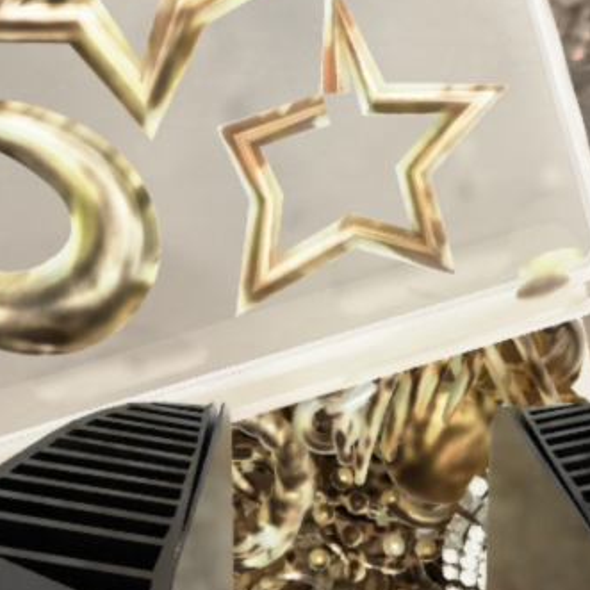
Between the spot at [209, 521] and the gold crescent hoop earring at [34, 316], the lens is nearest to the spot at [209, 521].
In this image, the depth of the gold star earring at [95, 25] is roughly 17.4 cm.
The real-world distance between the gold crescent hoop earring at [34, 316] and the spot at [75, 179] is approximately 1.7 cm.
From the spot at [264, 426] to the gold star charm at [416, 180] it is 4.3 cm.
